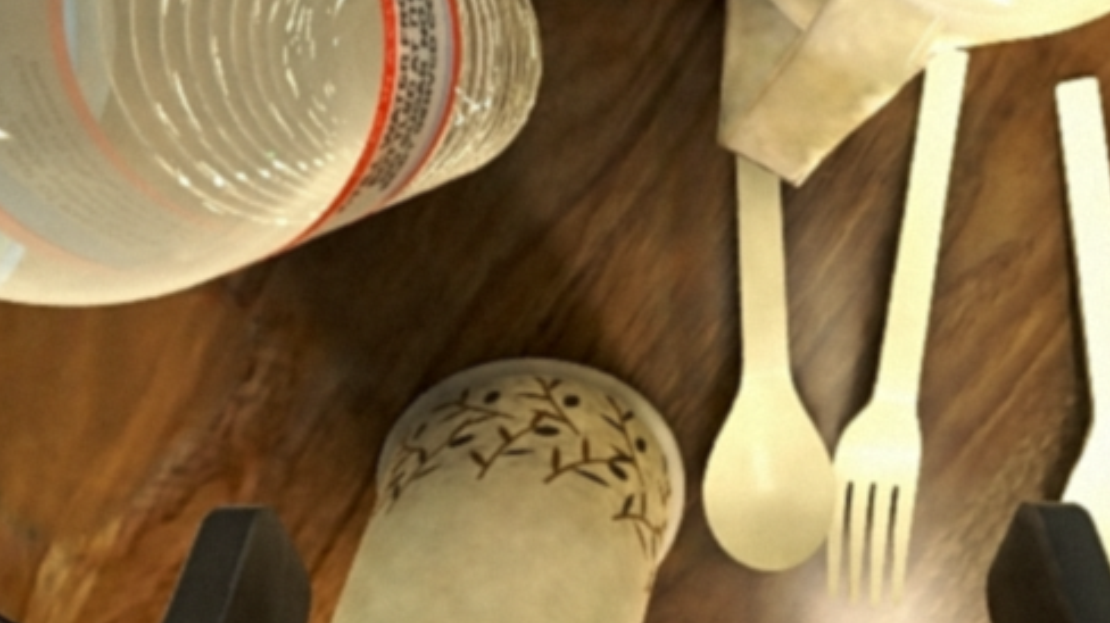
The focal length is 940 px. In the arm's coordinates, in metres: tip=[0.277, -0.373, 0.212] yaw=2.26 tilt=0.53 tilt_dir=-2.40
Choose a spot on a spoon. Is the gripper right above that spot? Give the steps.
Spoon: at (760, 453)
Where the gripper would land: (668, 261)
Offset right in the image ≈ 0.027 m
Offset up in the image ≈ -0.055 m
Image right, in the arm's axes = (cos(yaw), sin(yaw)) = (cos(2.26), sin(2.26)) = (-0.636, 0.772)
Image up, in the arm's axes = (-sin(yaw), cos(yaw)) = (-0.772, -0.636)
Move = offset right · image right + offset up · image up = 0.027 · (-0.636, 0.772) + (-0.055) · (-0.772, -0.636) = (0.025, 0.056) m
New position = tip + move = (0.277, -0.373) + (0.025, 0.056) = (0.302, -0.317) m
Distance to move = √(0.025² + 0.056²) = 0.061 m
Lined up (within 0.02 m)? 0.061 ≥ 0.02, so no
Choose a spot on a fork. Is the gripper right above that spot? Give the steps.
Fork: at (867, 442)
Where the gripper would land: (668, 261)
Offset right in the image ≈ 0.057 m
Offset up in the image ≈ -0.051 m
Image right, in the arm's axes = (cos(yaw), sin(yaw)) = (cos(2.26), sin(2.26)) = (-0.636, 0.772)
Image up, in the arm's axes = (-sin(yaw), cos(yaw)) = (-0.772, -0.636)
Move = offset right · image right + offset up · image up = 0.057 · (-0.636, 0.772) + (-0.051) · (-0.772, -0.636) = (0.003, 0.076) m
New position = tip + move = (0.277, -0.373) + (0.003, 0.076) = (0.280, -0.297) m
Distance to move = √(0.003² + 0.076²) = 0.076 m
Lined up (within 0.02 m)? 0.076 ≥ 0.02, so no
